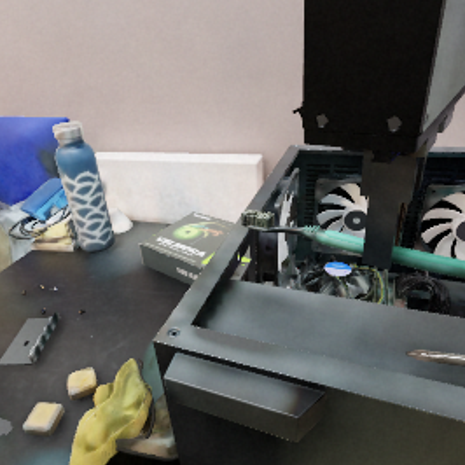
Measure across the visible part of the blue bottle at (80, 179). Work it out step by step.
Real span ≈ 22.3 cm
Edges: (70, 138), (98, 251)
Apparent span = √((98 − 70)² + (251 − 138)²) = 116 px
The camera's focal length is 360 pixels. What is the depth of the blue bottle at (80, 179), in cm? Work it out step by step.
Distance = focal length × real span ÷ apparent span = 360 × 22.3 ÷ 116 = 69.2 cm
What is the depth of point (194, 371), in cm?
20.3
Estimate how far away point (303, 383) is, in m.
0.187
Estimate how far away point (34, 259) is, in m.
0.743
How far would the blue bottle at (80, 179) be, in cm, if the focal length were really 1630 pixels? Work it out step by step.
Distance = focal length × real span ÷ apparent span = 1630 × 22.3 ÷ 116 = 313.4 cm
